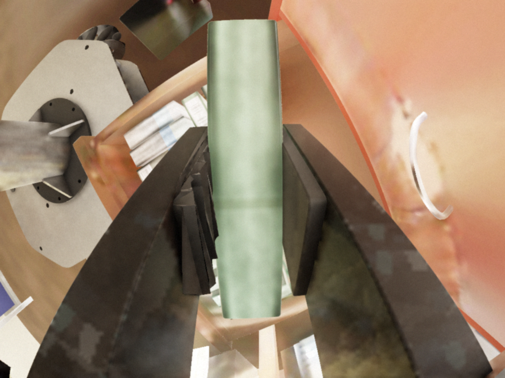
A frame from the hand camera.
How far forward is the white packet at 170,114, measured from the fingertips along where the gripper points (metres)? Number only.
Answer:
0.160
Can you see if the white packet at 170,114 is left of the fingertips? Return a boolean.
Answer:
true
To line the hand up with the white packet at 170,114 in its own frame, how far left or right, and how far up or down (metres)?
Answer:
left 0.076 / down 0.011
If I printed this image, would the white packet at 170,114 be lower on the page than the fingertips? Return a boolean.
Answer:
false
